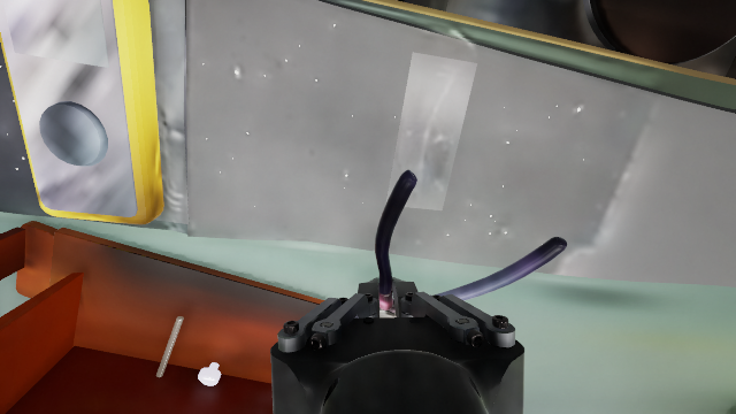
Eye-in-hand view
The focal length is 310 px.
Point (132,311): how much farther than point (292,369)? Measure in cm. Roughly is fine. by 20cm
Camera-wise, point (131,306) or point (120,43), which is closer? Point (120,43).
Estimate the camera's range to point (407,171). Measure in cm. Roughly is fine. Around 17cm.
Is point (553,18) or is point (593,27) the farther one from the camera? That's point (553,18).
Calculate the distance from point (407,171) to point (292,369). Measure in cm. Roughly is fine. They're about 11cm apart.
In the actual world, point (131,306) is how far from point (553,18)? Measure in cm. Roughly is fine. About 69cm apart.
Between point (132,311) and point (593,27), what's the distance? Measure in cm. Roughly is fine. Somewhere around 64cm.
